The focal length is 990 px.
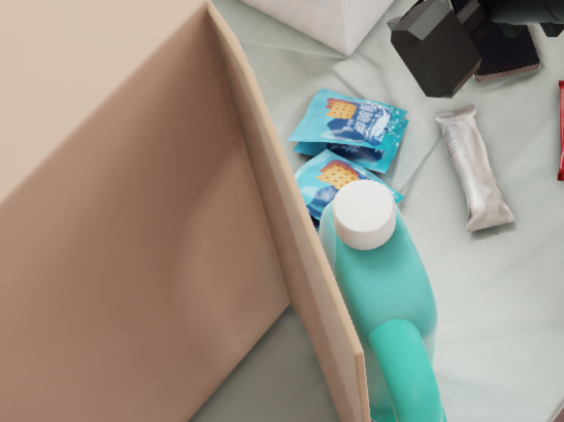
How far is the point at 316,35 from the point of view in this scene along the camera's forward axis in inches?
42.85

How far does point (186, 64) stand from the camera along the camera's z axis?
0.572 m

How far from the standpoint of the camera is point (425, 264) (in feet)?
3.171

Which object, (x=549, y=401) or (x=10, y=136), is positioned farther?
(x=549, y=401)

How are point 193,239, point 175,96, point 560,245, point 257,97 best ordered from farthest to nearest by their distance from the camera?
point 560,245 > point 193,239 > point 175,96 > point 257,97

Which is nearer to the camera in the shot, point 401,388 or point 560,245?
point 401,388

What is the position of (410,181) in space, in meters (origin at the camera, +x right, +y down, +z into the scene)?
(0.131, -0.030, 1.006)

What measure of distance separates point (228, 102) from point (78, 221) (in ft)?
0.413

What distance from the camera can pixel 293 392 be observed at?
924 millimetres

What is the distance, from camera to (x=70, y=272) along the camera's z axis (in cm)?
60.2

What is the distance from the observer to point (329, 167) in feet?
3.272

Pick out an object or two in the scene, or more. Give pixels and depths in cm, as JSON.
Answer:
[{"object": "blue sachet", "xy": [353, 116], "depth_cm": 100.9}]

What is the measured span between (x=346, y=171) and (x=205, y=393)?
260mm

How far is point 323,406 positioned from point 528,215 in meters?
0.280

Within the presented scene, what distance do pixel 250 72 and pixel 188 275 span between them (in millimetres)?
243

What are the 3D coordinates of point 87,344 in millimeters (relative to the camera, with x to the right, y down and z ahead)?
(-130, 90, 672)

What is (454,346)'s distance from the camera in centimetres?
92.6

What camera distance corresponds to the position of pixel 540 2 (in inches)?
25.45
